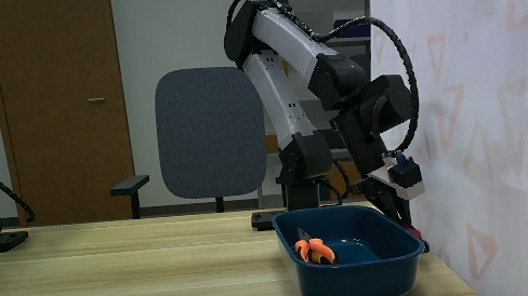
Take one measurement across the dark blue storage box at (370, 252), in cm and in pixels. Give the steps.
Physical size: about 17.3 cm
Opposite edges: (284, 262), (425, 247)
Size in pixels = sqrt((425 - 284)^2 + (262 - 247)^2) = 142 px
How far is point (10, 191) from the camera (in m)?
0.771
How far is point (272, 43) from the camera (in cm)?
77.2
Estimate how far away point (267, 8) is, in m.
0.779
